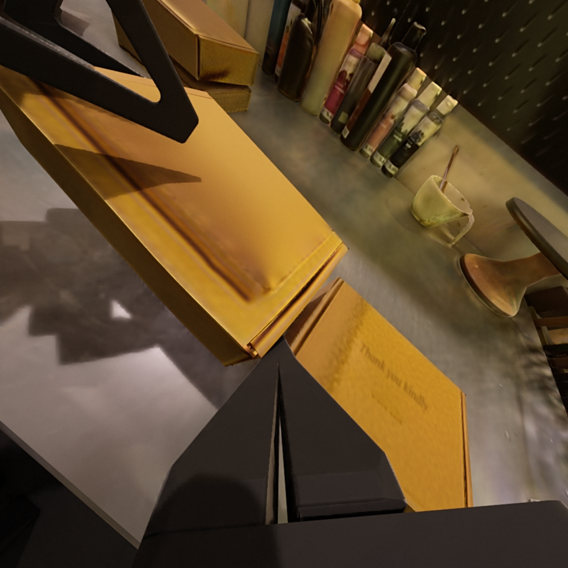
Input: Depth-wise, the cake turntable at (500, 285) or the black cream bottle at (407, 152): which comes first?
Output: the cake turntable
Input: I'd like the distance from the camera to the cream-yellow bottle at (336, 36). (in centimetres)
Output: about 38.3 centimetres
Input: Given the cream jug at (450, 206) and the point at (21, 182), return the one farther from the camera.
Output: the cream jug at (450, 206)
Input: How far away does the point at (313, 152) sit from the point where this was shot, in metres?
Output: about 0.404 metres
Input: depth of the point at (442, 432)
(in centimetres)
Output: about 15.6 centimetres
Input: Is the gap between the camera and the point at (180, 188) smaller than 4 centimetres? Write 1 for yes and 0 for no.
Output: 0
